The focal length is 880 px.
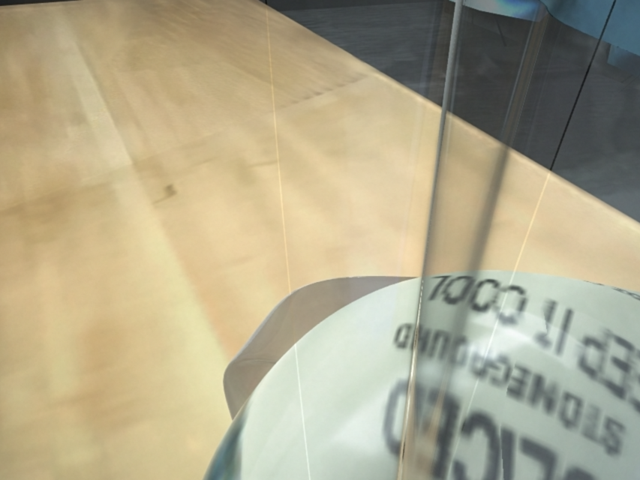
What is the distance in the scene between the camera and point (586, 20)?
4.41 inches

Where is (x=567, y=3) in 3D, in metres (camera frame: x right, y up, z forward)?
(0.032, 0.030, 0.111)

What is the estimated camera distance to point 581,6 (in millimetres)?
112

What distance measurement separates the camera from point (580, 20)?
0.368 ft

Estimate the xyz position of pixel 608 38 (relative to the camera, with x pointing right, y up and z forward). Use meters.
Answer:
(0.037, 0.026, 0.112)

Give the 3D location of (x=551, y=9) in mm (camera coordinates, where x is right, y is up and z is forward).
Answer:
(29, 29, 109)

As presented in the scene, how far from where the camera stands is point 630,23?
110mm

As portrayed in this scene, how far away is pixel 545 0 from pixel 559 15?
1.1 cm

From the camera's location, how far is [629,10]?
110mm

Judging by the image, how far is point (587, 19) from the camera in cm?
11.2

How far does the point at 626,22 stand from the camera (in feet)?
0.362

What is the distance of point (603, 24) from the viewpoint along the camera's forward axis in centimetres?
11.1

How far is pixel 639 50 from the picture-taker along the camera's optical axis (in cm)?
11.1
